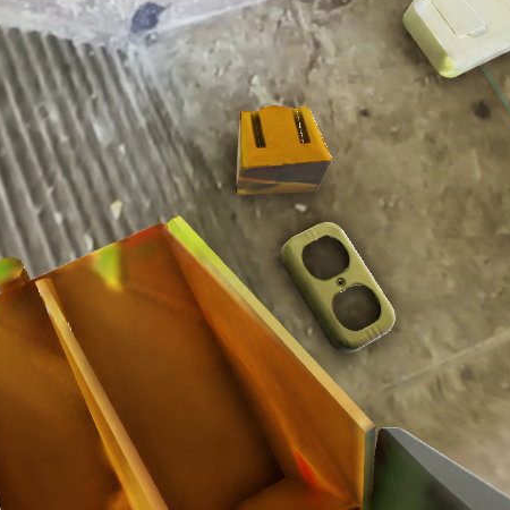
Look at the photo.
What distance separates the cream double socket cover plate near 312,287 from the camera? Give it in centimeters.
42.4 cm
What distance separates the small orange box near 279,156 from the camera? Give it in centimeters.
41.3 cm
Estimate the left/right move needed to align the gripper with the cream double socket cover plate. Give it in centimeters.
right 9.5 cm
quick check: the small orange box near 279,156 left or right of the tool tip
right
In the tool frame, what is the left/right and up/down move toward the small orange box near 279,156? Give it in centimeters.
right 7.2 cm, down 4.9 cm
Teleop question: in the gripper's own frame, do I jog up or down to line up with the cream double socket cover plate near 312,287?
down
